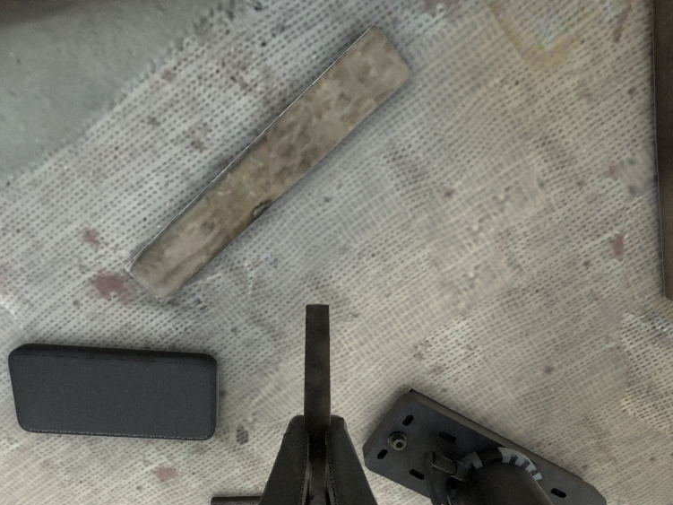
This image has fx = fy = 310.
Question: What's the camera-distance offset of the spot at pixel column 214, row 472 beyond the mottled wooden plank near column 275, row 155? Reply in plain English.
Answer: Along the depth axis, the spot at pixel column 214, row 472 lies beyond the mottled wooden plank near column 275, row 155 by 7.3 centimeters.

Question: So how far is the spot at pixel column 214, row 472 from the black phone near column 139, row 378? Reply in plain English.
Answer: The direct distance between the spot at pixel column 214, row 472 and the black phone near column 139, row 378 works out to 10.9 centimeters.

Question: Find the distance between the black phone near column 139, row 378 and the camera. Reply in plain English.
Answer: The black phone near column 139, row 378 is at a depth of 22.2 centimeters.

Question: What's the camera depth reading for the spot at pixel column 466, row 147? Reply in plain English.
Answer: From the lens, the spot at pixel column 466, row 147 is about 21.2 centimeters away.

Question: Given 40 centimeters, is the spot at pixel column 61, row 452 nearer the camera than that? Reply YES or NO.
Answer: YES

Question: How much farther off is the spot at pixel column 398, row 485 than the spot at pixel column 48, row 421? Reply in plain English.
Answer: Seen from the camera, the spot at pixel column 398, row 485 lies further off than the spot at pixel column 48, row 421 by about 5.6 centimeters.

